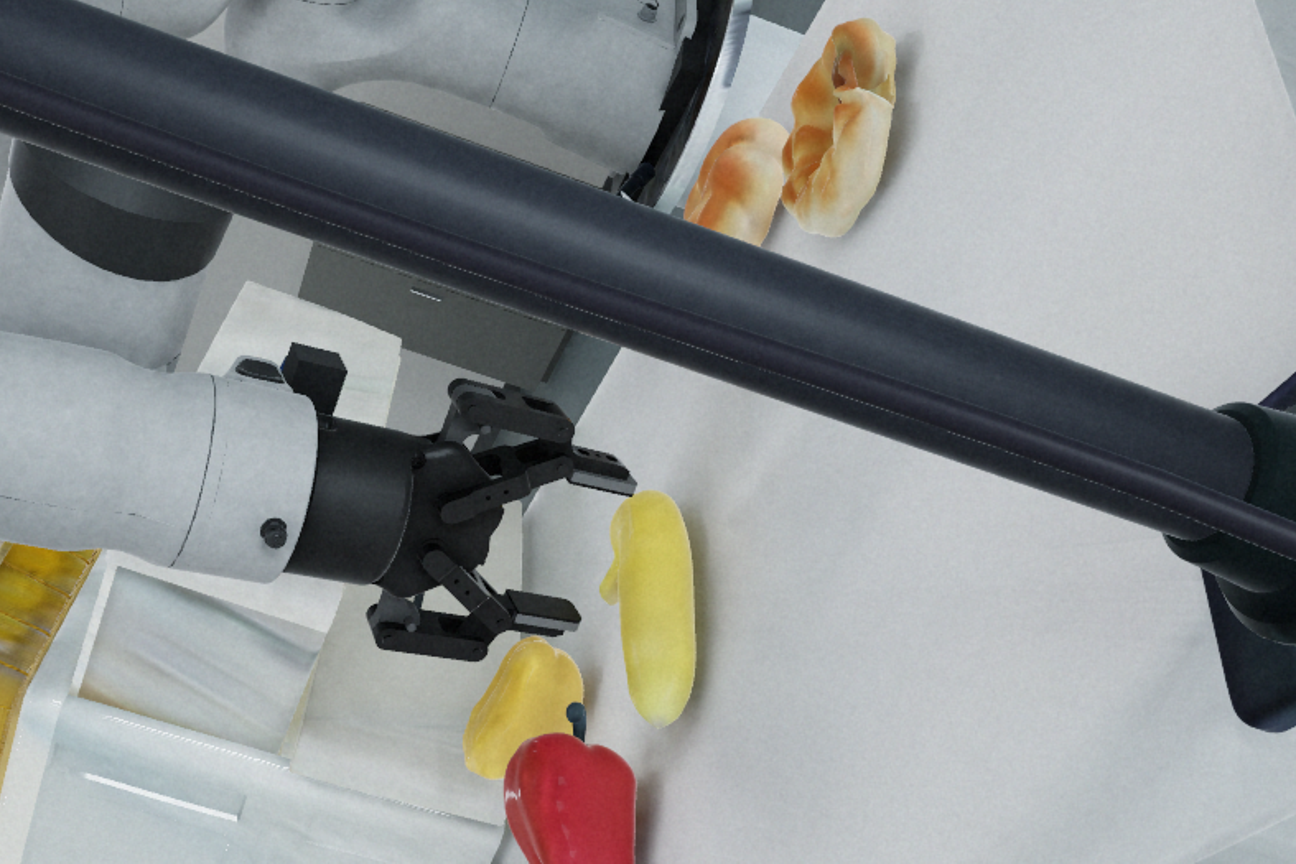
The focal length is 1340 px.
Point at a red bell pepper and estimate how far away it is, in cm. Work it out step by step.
Pixel: (565, 774)
Edge pixels: (504, 782), (636, 782)
Span in the image = 636 - 504 = 132 px
Actual span ≈ 6.5 cm
Depth = focal length × actual span / span in the image = 1340 × 6.5 / 132 = 66.0 cm
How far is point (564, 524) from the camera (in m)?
1.053
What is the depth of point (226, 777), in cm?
87.8
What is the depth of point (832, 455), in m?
0.566
